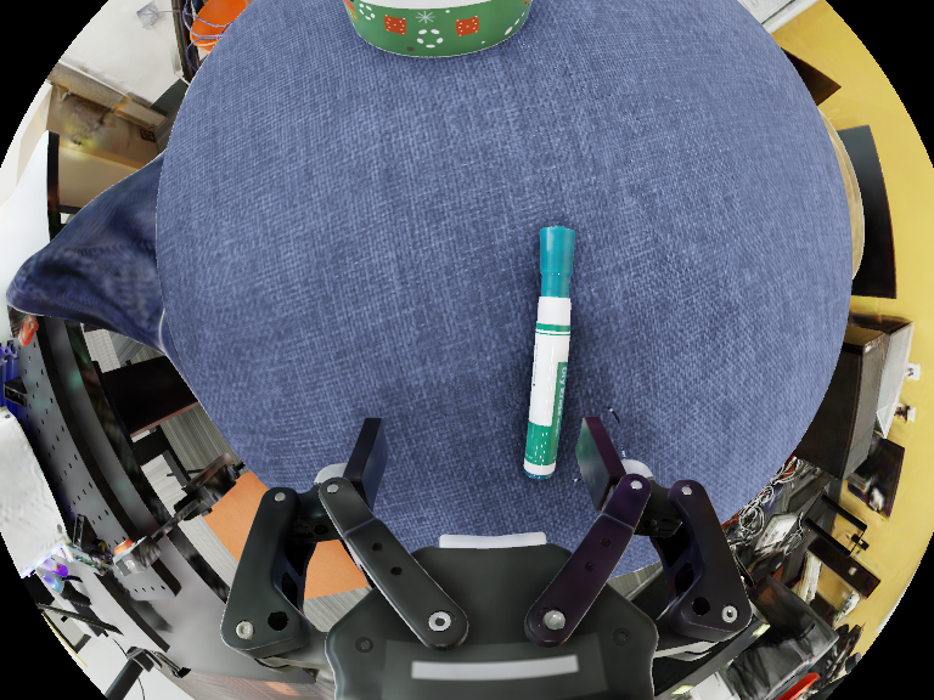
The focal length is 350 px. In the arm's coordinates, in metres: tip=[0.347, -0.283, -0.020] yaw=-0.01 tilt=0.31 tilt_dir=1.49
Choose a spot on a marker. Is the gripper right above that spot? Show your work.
Marker: at (546, 368)
Going straight down, the gripper lands at: (478, 399)
Error right in the image ≈ 0.032 m
Error up in the image ≈ 0.020 m
Image right, in the arm's axes = (cos(yaw), sin(yaw)) = (cos(-0.01), sin(-0.01)) = (1.000, -0.010)
Image up, in the arm's axes = (-sin(yaw), cos(yaw)) = (0.010, 1.000)
Move = error right × image right + error up × image up = 0.032 × (1.000, -0.010) + 0.020 × (0.010, 1.000) = (0.032, 0.020) m
Goal = tip + move = (0.347, -0.283) + (0.032, 0.020) = (0.379, -0.263) m
Distance to move = √(0.032² + 0.020²) = 0.038 m
Lined up (within 0.02 m)? 0.038 ≥ 0.02, so no
